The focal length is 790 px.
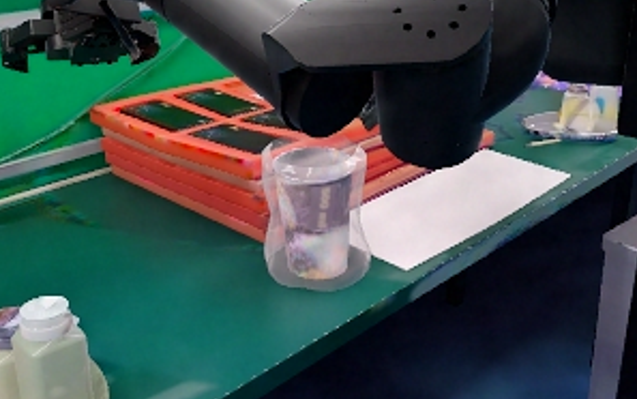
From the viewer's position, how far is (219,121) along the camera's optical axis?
125.4 cm

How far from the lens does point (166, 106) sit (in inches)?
51.92

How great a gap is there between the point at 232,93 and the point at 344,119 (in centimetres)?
86.3

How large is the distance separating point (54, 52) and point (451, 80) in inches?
18.05

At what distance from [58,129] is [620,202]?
1.27m

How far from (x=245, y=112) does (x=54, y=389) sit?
652 millimetres

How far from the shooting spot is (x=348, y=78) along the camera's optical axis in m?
0.54

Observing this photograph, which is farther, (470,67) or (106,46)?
(106,46)

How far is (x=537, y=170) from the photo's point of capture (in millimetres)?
1331

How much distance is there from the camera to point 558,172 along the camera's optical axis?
132.2 cm

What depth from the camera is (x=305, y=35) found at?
46.9cm

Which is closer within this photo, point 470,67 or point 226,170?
point 470,67

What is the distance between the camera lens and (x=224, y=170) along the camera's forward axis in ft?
3.58

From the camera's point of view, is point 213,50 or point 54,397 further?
point 54,397

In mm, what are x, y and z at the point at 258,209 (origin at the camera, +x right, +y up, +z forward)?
(-79, -12, 1067)

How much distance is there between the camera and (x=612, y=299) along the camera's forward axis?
1.56 meters

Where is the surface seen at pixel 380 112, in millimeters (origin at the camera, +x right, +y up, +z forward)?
(41, 58, 524)
